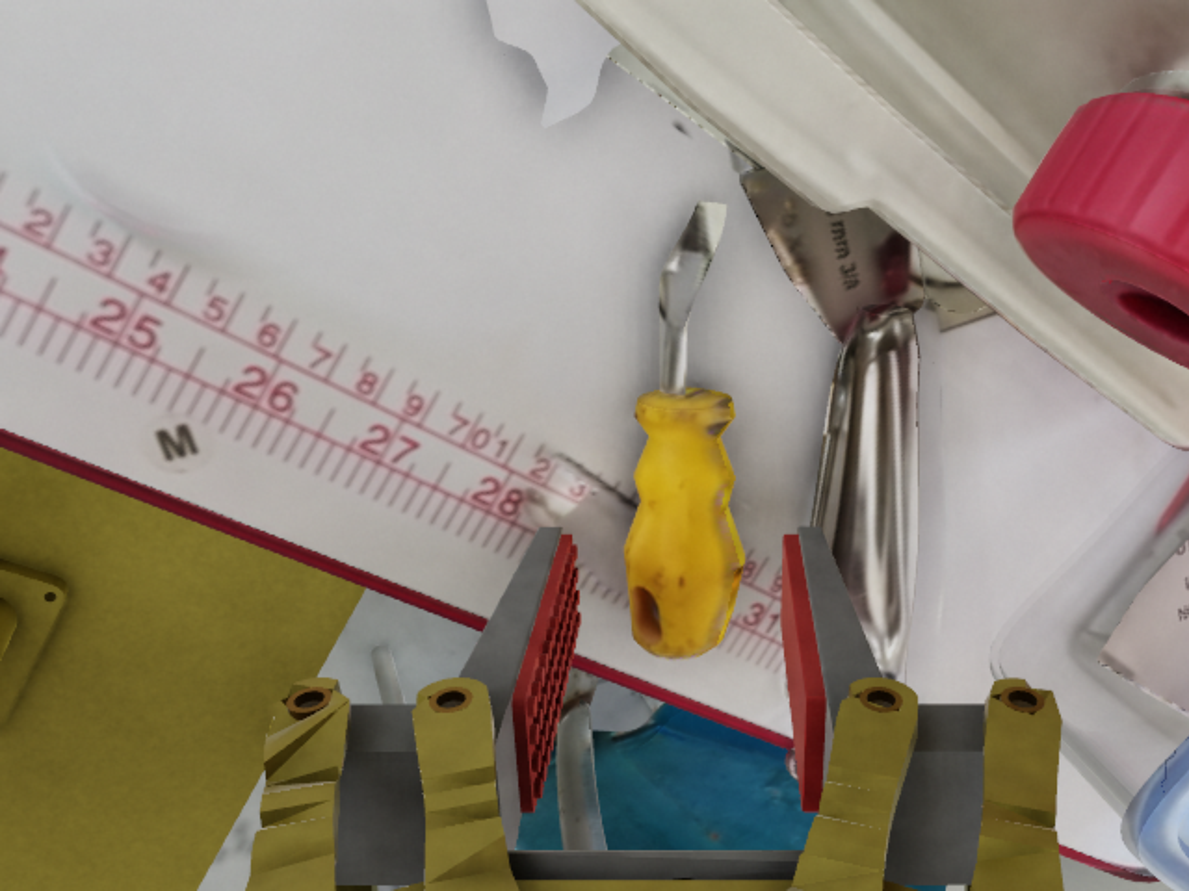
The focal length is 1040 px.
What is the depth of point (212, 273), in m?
0.19
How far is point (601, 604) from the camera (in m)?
0.24
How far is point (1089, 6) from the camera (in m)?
0.12
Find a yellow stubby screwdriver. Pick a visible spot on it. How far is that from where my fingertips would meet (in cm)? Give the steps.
Where the fingertips would meet: at (680, 581), depth ≈ 20.9 cm
Yellow stubby screwdriver: at (671, 552), depth ≈ 21.7 cm
Forward = object depth - fingertip depth = 21.7 - 20.9 = 0.8 cm
Right of the fingertips ≈ -0.2 cm
Down from the fingertips ≈ -0.5 cm
Total distance = √(forward² + right² + down²) = √(0.8² + (-0.2)² + (-0.5)²) = 1.0 cm
